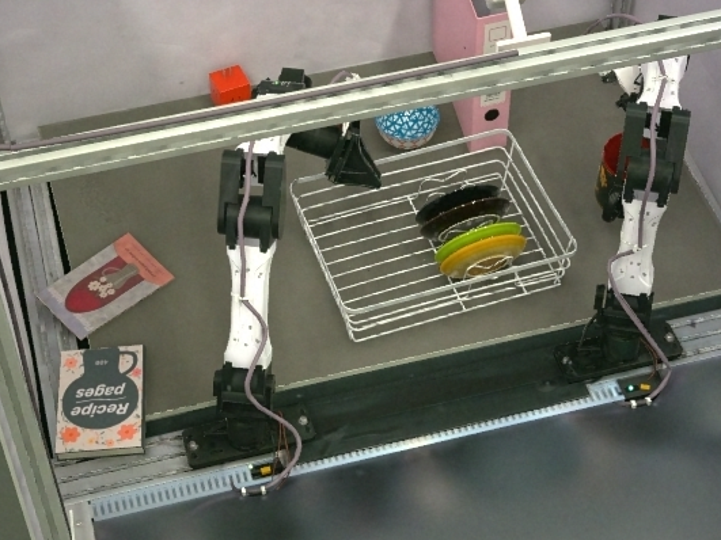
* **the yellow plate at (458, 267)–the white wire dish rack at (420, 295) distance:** 0.11 meters.
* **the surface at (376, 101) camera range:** 1.58 meters.
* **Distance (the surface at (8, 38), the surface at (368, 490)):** 1.03 meters.
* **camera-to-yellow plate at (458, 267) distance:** 2.56 meters.
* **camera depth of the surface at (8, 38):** 2.74 meters.
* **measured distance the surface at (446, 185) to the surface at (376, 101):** 1.22 meters.
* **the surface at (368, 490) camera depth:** 2.38 meters.
